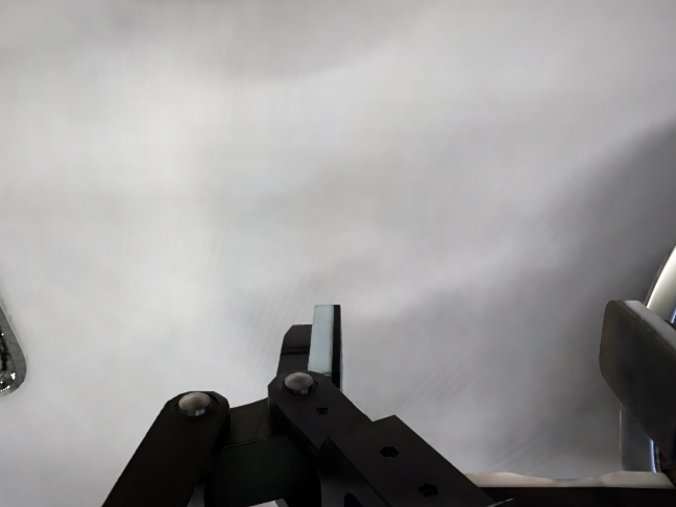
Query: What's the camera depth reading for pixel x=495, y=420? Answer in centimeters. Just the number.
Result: 25.8
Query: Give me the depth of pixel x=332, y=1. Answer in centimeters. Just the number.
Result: 23.5
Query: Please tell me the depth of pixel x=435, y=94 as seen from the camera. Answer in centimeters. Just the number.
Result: 24.0
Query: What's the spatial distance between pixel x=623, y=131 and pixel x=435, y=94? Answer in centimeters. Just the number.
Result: 7.4
